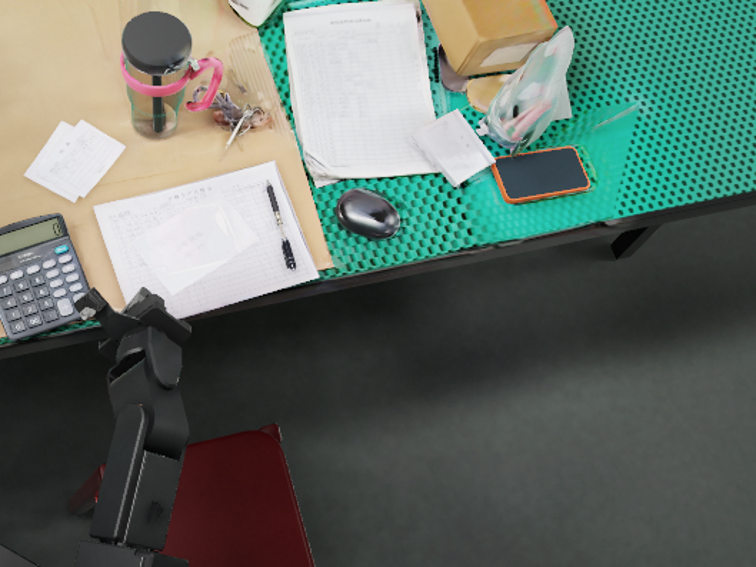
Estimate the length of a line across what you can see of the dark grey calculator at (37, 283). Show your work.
True size ~ 15.1 cm
Edge pixels: (14, 223), (54, 328)
Apparent size = sqrt((54 - 14)**2 + (328 - 223)**2) = 112 px
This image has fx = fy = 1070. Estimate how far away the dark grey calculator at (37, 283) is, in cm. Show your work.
Distance = focal length * true size / apparent size = 1070 * 15.1 / 112 = 144.3 cm
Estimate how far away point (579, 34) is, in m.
1.80
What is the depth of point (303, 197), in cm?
155.7
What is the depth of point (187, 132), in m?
1.57
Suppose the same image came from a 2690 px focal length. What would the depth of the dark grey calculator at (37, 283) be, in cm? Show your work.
Distance = focal length * true size / apparent size = 2690 * 15.1 / 112 = 362.7 cm
